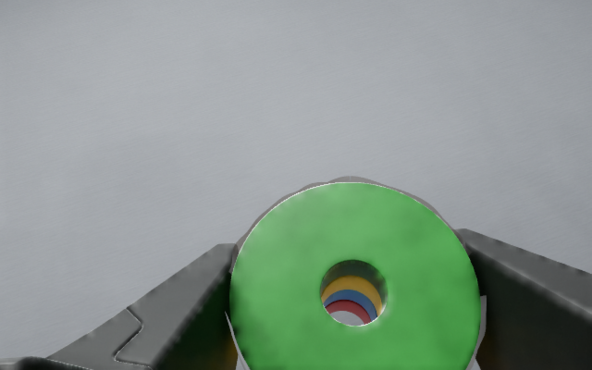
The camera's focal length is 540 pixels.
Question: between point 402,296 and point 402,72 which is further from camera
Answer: Point 402,72

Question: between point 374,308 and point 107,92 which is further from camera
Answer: Point 107,92

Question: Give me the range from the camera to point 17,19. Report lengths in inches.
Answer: About 12 in

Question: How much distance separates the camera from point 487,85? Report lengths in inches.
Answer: About 10 in

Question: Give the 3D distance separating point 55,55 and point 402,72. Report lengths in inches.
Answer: About 7 in

